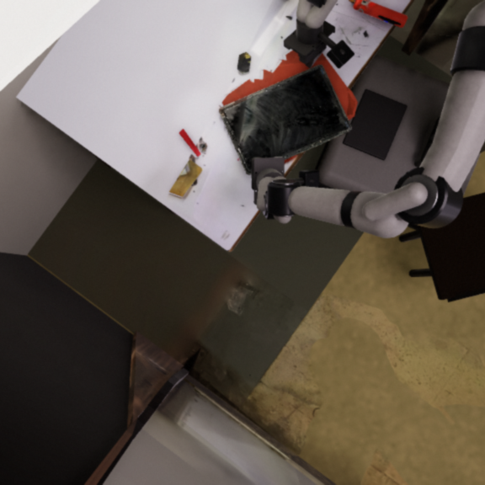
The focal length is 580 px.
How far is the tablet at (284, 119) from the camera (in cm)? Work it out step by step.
Real size ~ 26.6 cm
Edges: (232, 142), (337, 96)
Apparent size = sqrt((337 - 232)**2 + (142 - 96)**2) = 115 px
Depth = focal length * real size / apparent size = 580 * 26.6 / 115 = 134.2 cm
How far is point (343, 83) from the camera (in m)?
1.35
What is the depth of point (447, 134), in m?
0.85
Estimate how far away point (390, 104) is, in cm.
191.4
